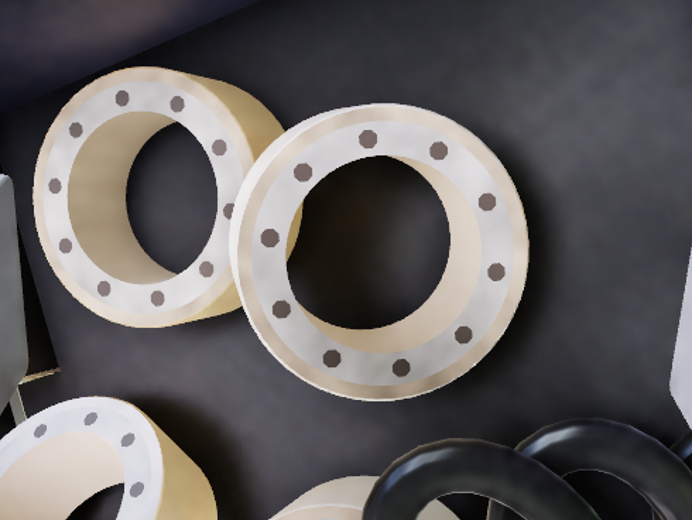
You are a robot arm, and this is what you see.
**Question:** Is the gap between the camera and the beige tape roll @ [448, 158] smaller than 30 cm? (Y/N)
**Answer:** Y.

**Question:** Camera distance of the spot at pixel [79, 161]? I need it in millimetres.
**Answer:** That's 172 mm.

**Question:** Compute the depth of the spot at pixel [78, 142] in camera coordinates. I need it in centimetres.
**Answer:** The spot at pixel [78, 142] sits about 17.0 cm away.

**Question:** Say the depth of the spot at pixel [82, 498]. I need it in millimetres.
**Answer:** 186 mm, roughly.

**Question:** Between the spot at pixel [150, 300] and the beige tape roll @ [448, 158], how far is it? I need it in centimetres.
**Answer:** About 5.4 cm, straight-line.

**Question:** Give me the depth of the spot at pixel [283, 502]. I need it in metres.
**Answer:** Roughly 0.181 m.

